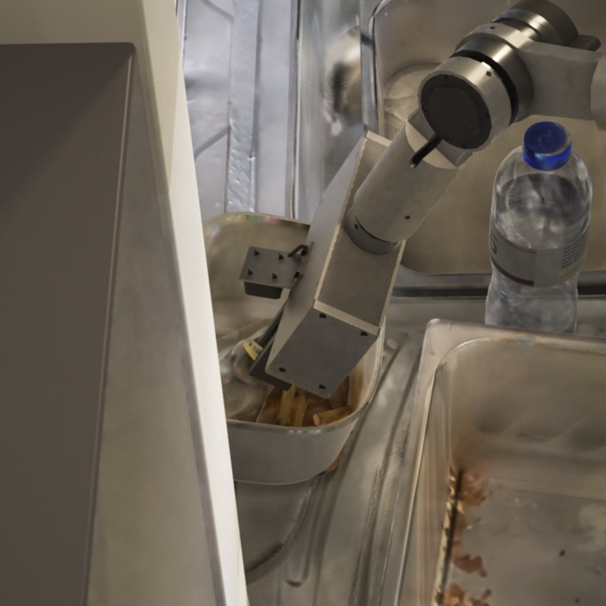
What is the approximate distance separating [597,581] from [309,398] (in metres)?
0.229

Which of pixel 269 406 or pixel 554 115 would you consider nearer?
pixel 554 115

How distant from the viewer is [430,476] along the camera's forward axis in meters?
1.258

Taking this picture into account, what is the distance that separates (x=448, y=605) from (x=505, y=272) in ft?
0.720

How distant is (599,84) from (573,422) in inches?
13.44

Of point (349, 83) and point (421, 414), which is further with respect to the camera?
point (349, 83)

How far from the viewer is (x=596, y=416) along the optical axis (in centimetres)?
132.5

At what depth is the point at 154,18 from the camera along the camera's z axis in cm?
63.7

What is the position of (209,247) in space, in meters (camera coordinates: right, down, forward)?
(-0.064, -0.038, 1.362)

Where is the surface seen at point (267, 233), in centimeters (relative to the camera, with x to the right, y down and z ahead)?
(-2.4, -4.7, 135.9)

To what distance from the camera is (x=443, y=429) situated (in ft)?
4.273

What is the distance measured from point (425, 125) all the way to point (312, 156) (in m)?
0.535

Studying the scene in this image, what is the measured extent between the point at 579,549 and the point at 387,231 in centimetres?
27.5

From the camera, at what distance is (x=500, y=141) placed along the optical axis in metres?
1.668

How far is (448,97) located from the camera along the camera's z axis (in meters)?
1.088

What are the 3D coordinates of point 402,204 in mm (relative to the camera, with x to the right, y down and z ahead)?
(57, -57, 1145)

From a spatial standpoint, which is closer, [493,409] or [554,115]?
[554,115]

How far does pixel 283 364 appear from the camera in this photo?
47.76 inches

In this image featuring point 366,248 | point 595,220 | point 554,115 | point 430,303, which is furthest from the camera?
point 595,220

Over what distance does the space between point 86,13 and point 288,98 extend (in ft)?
3.113

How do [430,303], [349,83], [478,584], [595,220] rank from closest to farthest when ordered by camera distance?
[478,584]
[430,303]
[595,220]
[349,83]

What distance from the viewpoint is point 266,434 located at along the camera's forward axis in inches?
49.59

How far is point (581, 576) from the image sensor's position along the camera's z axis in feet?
4.231
